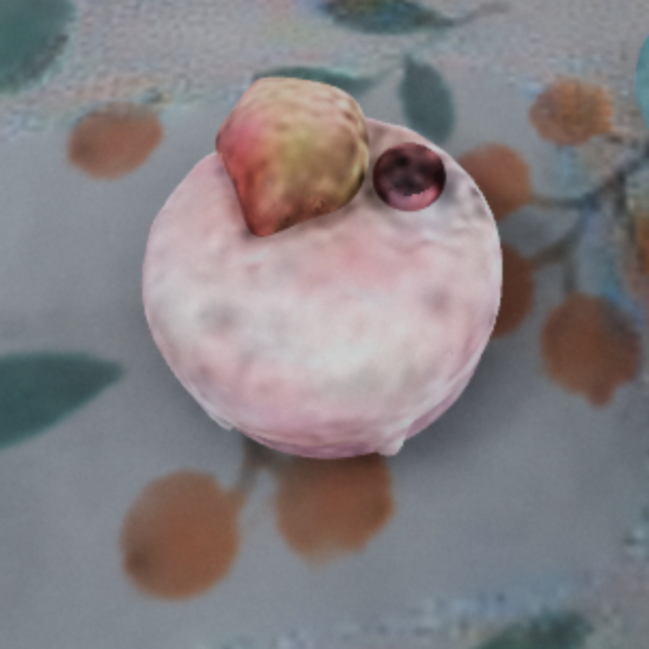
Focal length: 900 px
What's the length of the vector from point 162,578 to the pink round container at 380,249? Tell me briefly.
73 mm or so.

Tell me if point 481,361 is nearer to the camera than 430 mm. Answer yes or no.
yes

Point 132,158 vs the pink round container at 380,249, which is nearer the lens? Tell me briefly.
It looks like the pink round container at 380,249 is nearer.

From this vantage point, how far off is point 387,591? Tell me briefly.
Close to 162 mm.

what's the real distance point 473,458 to point 132,158
Tell me briefly.
My estimate is 107 mm.

